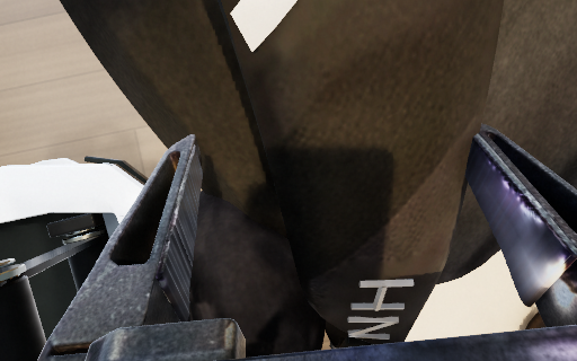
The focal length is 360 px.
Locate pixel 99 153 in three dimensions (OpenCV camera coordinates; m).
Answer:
(-0.496, -0.070, 0.956)

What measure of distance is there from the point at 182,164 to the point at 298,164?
0.034 meters

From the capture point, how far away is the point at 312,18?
78 mm

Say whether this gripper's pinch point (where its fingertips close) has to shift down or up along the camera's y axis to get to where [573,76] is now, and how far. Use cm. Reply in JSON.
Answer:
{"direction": "up", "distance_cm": 3.3}

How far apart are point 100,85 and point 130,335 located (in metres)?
1.038

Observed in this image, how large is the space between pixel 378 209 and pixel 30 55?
1.136m

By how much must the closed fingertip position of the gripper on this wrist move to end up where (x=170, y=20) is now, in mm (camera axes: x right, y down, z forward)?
(-55, -42, 1)

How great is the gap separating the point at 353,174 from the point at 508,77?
0.095 m

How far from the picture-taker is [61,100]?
3.114 feet

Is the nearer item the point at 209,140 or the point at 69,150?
the point at 209,140

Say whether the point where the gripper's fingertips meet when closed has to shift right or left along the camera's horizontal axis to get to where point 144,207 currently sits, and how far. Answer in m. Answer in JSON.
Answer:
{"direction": "left", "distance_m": 0.052}

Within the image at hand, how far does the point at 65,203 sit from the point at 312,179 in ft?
2.468

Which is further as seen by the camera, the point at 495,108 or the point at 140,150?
the point at 140,150

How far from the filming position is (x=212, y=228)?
159 mm

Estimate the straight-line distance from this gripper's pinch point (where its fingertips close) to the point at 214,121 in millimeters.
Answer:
47

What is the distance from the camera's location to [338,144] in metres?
0.093

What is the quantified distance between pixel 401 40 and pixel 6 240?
3.274 ft

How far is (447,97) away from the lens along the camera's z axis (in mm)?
99

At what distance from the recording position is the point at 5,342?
0.396m

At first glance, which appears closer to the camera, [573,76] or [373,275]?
[373,275]

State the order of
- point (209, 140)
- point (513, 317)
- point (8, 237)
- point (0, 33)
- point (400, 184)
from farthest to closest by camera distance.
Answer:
point (0, 33) > point (8, 237) > point (513, 317) > point (209, 140) > point (400, 184)

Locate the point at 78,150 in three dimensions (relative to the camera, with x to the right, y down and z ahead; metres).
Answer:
(-0.552, -0.078, 0.955)

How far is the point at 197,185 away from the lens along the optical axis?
0.367ft

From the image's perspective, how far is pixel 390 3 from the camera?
0.081 m

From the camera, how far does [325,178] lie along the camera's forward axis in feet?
0.321

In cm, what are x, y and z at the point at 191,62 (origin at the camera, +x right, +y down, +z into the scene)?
(-3.4, -4.1, 12.8)

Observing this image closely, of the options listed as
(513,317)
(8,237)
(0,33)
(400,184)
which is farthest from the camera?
(0,33)
